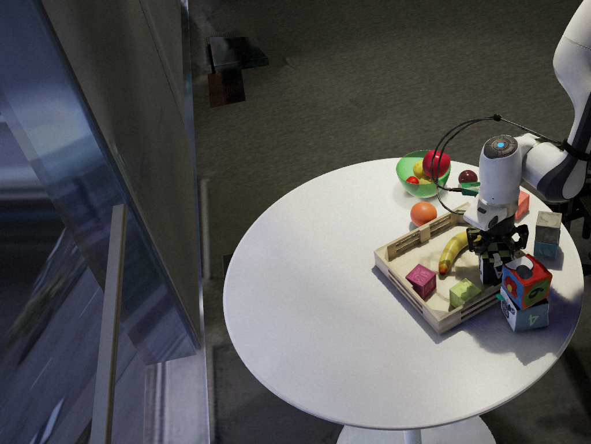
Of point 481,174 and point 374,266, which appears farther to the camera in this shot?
point 374,266

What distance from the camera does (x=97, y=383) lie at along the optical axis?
6.107 ft

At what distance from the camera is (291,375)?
5.240 ft

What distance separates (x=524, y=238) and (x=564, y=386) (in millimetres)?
1274

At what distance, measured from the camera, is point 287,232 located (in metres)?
1.947

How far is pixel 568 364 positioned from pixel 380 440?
0.800m

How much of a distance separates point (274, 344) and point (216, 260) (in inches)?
71.22

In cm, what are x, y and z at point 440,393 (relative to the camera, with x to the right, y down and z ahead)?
(31.6, 37.4, 149.5)

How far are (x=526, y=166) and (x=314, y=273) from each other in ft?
2.040

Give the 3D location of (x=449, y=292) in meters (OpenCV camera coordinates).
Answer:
(0.379, 0.173, 1.687)

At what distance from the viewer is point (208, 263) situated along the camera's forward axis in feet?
11.267

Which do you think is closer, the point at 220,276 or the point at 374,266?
the point at 374,266

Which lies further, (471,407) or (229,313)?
(229,313)

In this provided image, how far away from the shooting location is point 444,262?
1718 mm

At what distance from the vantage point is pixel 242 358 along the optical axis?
1.657m

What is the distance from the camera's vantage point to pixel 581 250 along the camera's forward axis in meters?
3.077

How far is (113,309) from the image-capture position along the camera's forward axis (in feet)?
6.731
